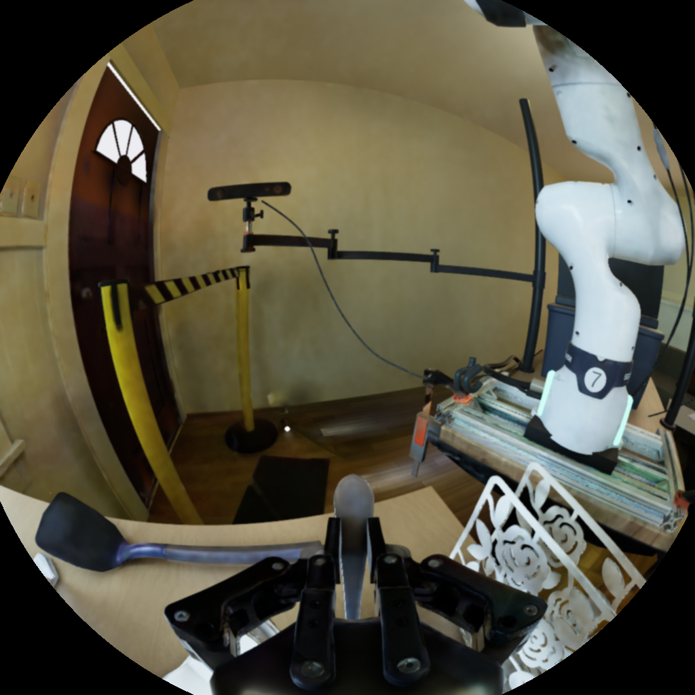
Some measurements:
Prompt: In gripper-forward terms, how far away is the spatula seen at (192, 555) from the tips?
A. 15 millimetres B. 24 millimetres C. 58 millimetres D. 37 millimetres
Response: D. 37 millimetres

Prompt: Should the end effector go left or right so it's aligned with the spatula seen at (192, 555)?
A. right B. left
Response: B. left

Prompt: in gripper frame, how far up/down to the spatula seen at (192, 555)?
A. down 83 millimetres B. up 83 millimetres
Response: A. down 83 millimetres

